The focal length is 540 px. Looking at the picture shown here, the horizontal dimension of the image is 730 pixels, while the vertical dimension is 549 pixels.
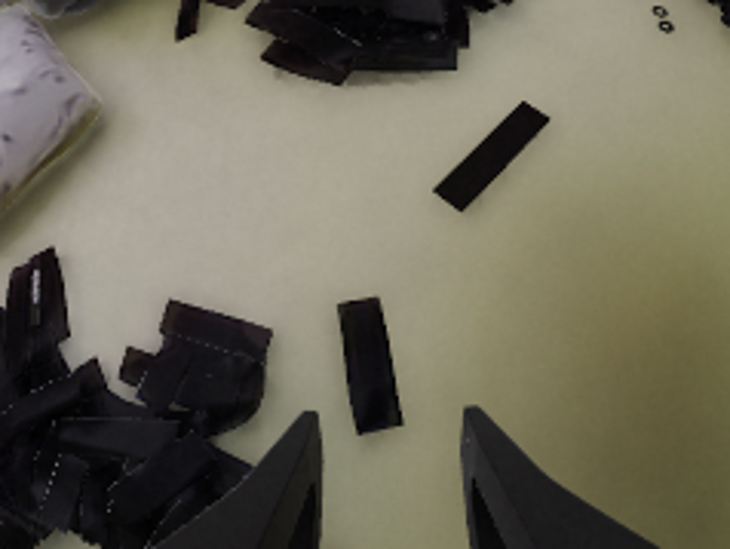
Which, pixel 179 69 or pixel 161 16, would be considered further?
pixel 161 16

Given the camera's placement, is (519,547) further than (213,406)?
No

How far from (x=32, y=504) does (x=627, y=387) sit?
22.7 cm

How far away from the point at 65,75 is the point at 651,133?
0.282 m

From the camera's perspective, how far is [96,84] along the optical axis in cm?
26.6

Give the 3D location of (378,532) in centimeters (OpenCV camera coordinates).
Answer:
(0.4, 8.5, 16.4)

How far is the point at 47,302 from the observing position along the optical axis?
21.4 centimetres

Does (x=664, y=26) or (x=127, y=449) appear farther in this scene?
(x=664, y=26)

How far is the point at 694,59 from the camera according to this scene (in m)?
0.208

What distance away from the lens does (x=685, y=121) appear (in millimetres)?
198

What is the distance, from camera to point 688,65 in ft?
0.680

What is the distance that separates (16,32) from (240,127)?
165 mm

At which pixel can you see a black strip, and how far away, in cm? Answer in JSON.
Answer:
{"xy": [507, 136], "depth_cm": 20.7}

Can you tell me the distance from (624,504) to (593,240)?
9.5cm

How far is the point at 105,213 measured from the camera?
0.230 m

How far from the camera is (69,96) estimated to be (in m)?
0.232

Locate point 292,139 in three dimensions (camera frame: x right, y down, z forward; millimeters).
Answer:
(-31, -58, 227)

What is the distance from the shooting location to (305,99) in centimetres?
23.4
